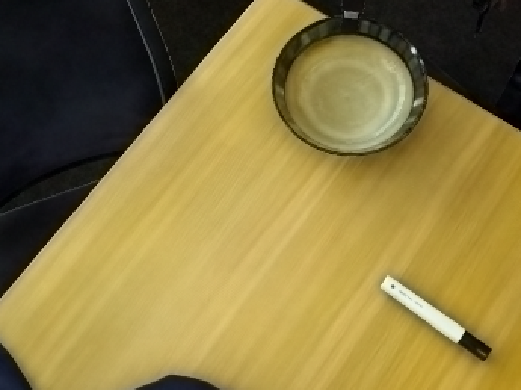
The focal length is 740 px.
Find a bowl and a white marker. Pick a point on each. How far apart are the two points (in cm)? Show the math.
Bowl: pixel (369, 79), depth ~ 100.6 cm
White marker: pixel (411, 301), depth ~ 87.7 cm
Offset across the image ~ 26.8 cm
Depth offset = 100.6 - 87.7 = 12.9 cm
Distance = sqrt(offset across the image**2 + depth offset**2) = sqrt(26.8**2 + 12.9**2) = 29.7 cm
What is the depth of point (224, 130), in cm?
100.4
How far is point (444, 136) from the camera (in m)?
0.980
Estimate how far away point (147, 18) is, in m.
0.944
